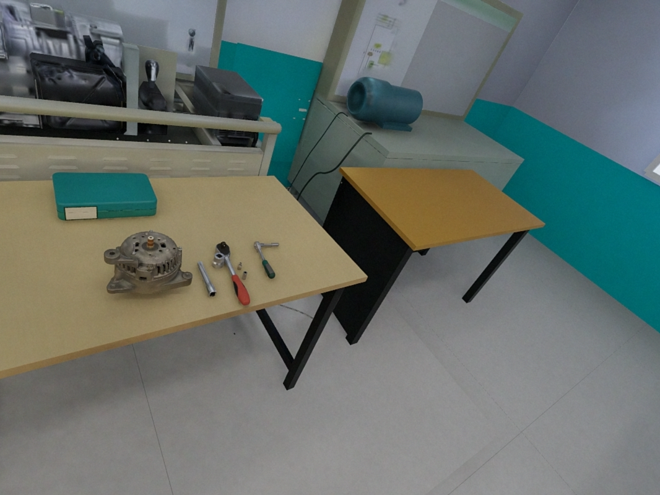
1. Compare the teal container located at (x=73, y=202) with the alternator housing located at (x=127, y=262): which one is closer to the camera?
alternator housing
2. Would you mind estimating how wide the alternator housing located at (x=127, y=262) is? In cm, please.
13.0
